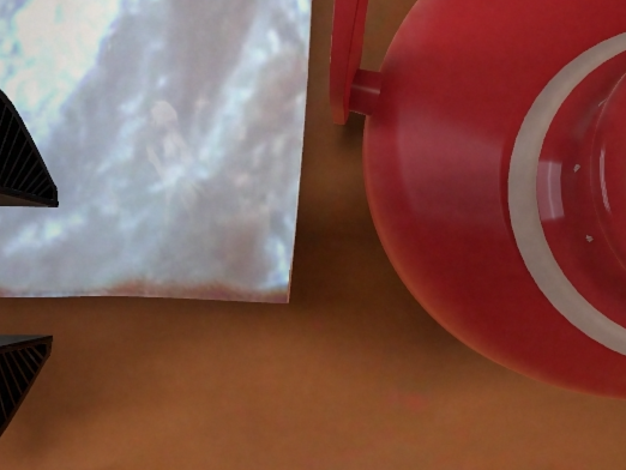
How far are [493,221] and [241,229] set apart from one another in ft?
0.27

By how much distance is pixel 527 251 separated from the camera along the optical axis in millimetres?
134

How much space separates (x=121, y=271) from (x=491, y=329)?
0.345 feet

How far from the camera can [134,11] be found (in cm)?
20.0

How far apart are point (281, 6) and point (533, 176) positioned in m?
0.10

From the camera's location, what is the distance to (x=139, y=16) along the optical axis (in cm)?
20.0

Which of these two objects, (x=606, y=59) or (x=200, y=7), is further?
(x=200, y=7)

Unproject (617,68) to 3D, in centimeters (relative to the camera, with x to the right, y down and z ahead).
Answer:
(5.7, -3.1, 13.0)

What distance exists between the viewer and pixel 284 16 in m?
0.20

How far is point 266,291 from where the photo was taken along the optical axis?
19.7 cm

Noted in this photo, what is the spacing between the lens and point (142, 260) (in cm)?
19.8

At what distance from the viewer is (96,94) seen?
0.652ft

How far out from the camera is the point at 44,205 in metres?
0.18

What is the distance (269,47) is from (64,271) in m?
0.09

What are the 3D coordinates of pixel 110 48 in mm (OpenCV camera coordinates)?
(-60, -55, 200)

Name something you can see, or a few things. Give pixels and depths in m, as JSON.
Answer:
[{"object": "red rounded container", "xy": [451, 100], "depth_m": 0.150}]

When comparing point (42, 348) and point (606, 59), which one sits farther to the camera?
point (42, 348)
